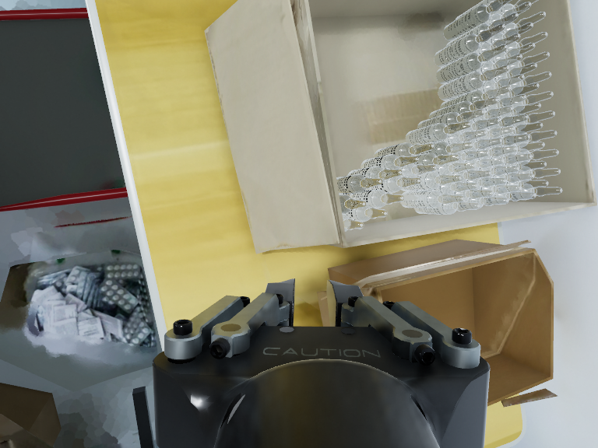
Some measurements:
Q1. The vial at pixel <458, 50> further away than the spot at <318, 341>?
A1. yes

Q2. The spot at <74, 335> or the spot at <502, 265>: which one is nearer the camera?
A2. the spot at <502, 265>

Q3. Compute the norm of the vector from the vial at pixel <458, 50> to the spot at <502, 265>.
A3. 22.3cm

